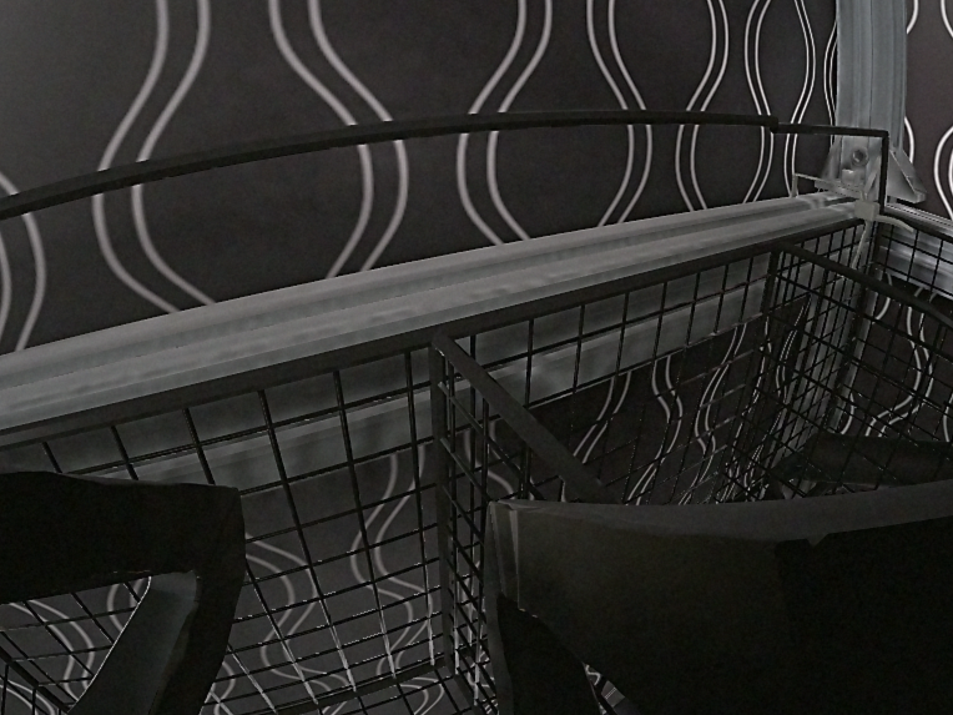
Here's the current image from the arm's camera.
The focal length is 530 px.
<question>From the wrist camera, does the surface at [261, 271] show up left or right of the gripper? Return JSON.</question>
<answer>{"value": "left"}</answer>
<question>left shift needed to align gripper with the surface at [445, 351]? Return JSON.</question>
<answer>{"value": false}</answer>
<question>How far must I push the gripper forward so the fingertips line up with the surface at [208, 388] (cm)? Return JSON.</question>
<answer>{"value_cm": 0.8}</answer>
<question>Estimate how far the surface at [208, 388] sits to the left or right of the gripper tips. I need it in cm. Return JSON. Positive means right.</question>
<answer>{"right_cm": -2.4}</answer>
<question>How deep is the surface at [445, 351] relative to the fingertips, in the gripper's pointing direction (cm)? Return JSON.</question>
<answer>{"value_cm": 1.7}</answer>
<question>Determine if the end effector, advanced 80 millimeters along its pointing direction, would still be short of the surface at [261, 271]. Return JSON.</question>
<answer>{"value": false}</answer>
